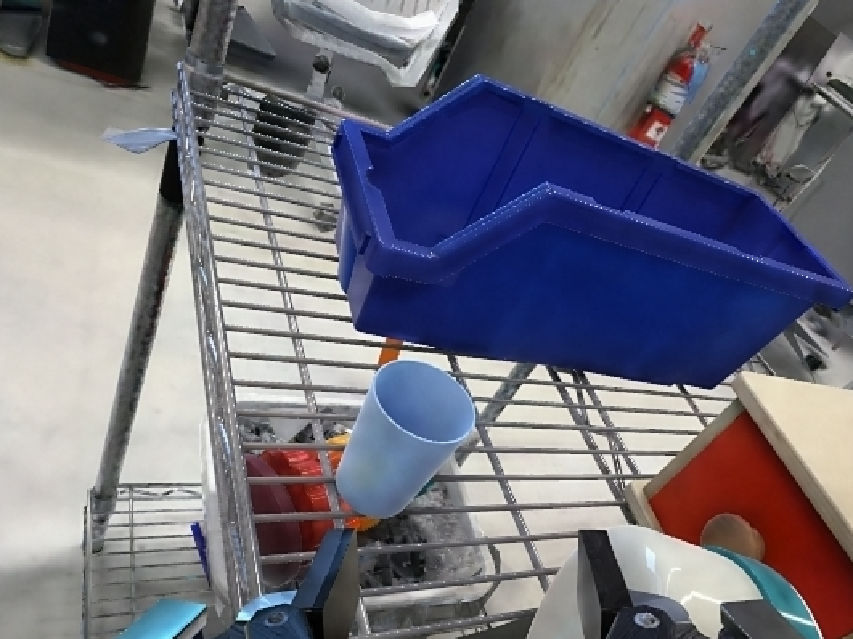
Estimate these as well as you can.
**Question:** Range to the light blue cup at (395, 469)?
[a] 410 mm [b] 821 mm [c] 290 mm [d] 580 mm
**Answer:** c

**Question:** does the gripper need to shift right to line up with the blue plastic bin at (540, 262)
[a] No [b] Yes
**Answer:** b

**Question:** Is the light blue cup at (395, 469) located at the right of the gripper, in this picture?
[a] No [b] Yes
**Answer:** a

**Question:** If I wanted my jaws lined up with point (457, 170), how far would I slide sideways?
**Answer:** 16 mm to the left

**Question:** In the photo, does point (431, 379) appear to the left of the hand?
[a] No [b] Yes
**Answer:** b

